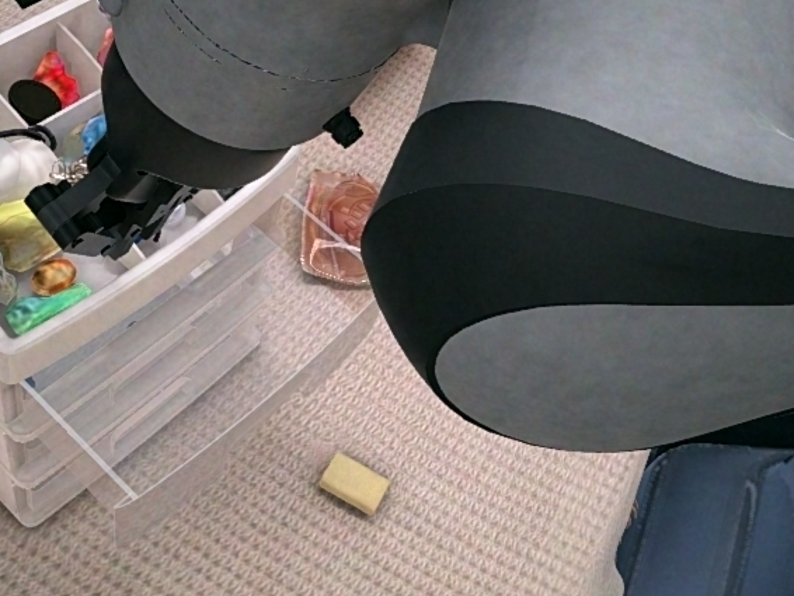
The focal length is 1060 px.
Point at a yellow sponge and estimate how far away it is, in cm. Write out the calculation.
Pixel: (341, 477)
Edge pixels: (326, 468), (381, 498)
Size in the image = √((381 - 326)² + (498 - 468)²) = 63 px
True size ≈ 4.1 cm
Depth = focal length · true size / size in the image = 1060 · 4.1 / 63 = 69.0 cm
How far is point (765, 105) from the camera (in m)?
0.222
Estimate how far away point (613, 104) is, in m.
0.213
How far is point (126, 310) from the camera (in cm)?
55.3
